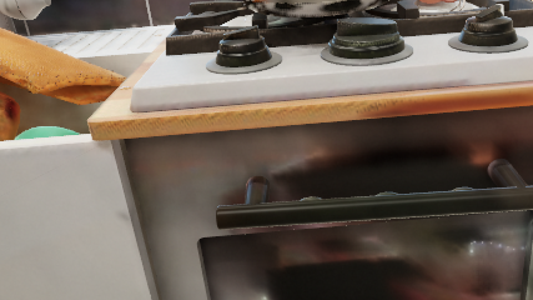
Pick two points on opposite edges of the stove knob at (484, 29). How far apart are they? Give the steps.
Real size ≈ 3.5 cm
Opposite edges: (458, 38), (512, 21)
Size in the image = √((512 - 458)² + (38 - 21)²) = 57 px
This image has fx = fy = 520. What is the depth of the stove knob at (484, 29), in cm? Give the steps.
Depth = focal length × real size / size in the image = 520 × 3.5 / 57 = 31.9 cm
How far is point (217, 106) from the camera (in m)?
0.307
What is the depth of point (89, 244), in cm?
33.4
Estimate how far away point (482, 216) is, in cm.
37.2
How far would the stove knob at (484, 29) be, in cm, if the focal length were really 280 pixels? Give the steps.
Depth = focal length × real size / size in the image = 280 × 3.5 / 57 = 17.2 cm
